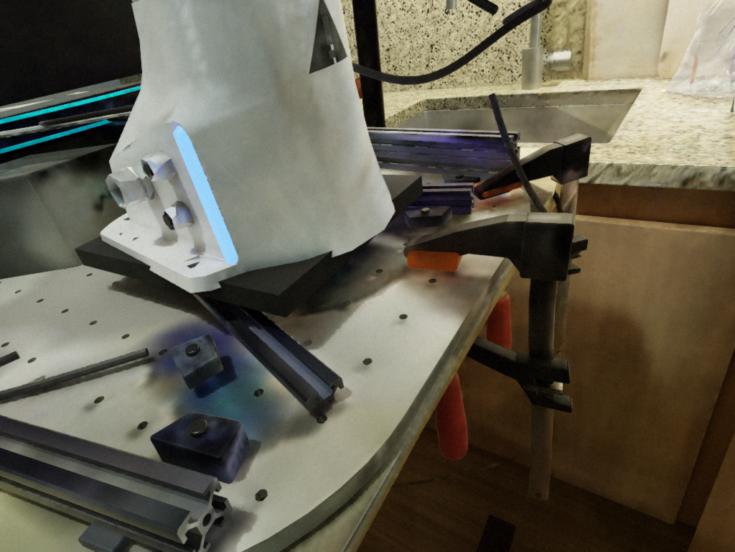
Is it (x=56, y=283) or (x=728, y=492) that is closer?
(x=56, y=283)

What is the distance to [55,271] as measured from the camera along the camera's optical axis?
38.9 cm

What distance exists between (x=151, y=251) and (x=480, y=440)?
998 mm

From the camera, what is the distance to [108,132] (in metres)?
0.544

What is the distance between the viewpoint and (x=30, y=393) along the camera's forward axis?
0.247 metres

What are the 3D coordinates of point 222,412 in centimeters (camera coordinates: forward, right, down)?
(21.2, -6.9, 6.5)

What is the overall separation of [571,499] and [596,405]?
37.5cm

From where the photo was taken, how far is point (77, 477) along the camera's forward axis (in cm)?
16.0

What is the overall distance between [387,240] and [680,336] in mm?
590

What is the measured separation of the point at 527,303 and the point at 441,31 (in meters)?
0.828

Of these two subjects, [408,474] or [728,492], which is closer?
[728,492]

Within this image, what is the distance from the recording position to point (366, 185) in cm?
26.8

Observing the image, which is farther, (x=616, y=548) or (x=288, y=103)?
(x=616, y=548)

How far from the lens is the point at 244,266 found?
0.815ft

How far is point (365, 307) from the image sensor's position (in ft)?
0.885

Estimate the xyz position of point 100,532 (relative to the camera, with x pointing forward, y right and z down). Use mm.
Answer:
(162, -98, 94)

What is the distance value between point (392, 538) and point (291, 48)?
3.668 feet

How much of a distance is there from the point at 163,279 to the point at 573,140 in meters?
0.337

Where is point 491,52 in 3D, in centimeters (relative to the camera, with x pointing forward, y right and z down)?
(116.5, 32.7, -58.8)

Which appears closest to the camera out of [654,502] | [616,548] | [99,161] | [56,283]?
[56,283]

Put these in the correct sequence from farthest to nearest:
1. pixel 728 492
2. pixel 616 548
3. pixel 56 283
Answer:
pixel 616 548 → pixel 728 492 → pixel 56 283

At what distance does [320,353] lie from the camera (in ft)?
0.781

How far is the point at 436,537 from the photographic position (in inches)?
40.90
